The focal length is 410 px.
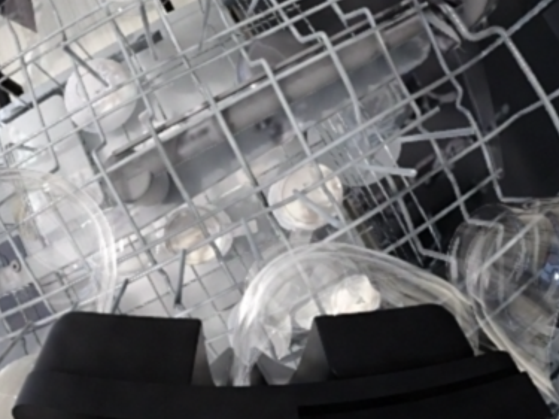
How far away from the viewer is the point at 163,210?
0.973 ft

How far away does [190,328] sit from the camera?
0.162ft

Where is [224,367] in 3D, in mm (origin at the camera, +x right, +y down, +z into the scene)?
(-15, 46, 113)

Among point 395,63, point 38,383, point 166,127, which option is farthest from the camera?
point 395,63

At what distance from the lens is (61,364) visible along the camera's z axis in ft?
0.136

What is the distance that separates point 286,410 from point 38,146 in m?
0.601

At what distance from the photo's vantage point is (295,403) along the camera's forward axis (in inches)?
1.58

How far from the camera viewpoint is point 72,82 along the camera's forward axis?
489 mm

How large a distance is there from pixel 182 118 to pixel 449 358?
216 millimetres

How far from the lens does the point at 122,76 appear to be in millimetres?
506

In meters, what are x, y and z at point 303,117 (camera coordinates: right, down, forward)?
(0.019, -0.070, 0.306)

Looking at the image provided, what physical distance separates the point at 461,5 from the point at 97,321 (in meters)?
0.265

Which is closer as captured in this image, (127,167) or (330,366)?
(330,366)

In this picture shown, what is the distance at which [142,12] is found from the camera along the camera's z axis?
0.160m

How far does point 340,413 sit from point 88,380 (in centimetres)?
2.7

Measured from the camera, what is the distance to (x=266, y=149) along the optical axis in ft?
0.997

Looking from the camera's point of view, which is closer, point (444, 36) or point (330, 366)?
point (330, 366)

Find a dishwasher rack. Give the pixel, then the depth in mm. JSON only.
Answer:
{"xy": [151, 185], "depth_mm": 242}
